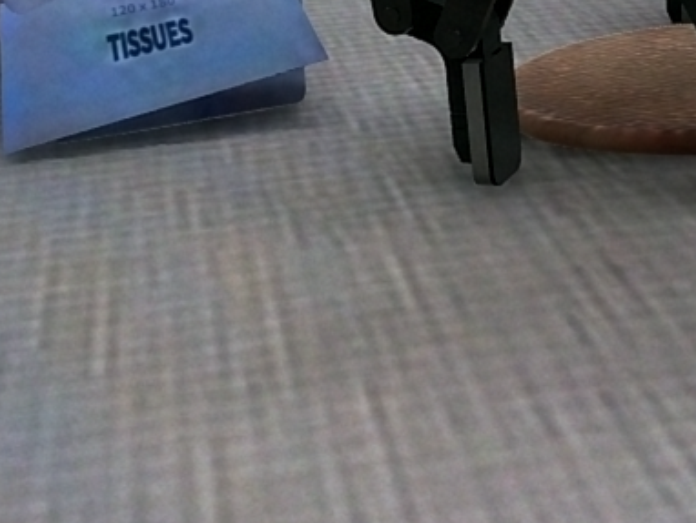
Operator: Give me the range from the camera to the point at column 272, row 44.
Robot: 24.5 in
Operator: Give me the range from the camera to the point at column 558, row 132.
Robot: 22.6 in
Operator: Give me the range from the camera to the point at column 228, row 37.
Robot: 24.5 in
Operator: Give me the range from the camera to the point at column 28, row 86.
Robot: 24.3 in
Operator: Give me the range from the camera to the point at column 59, row 102.
Robot: 24.3 in
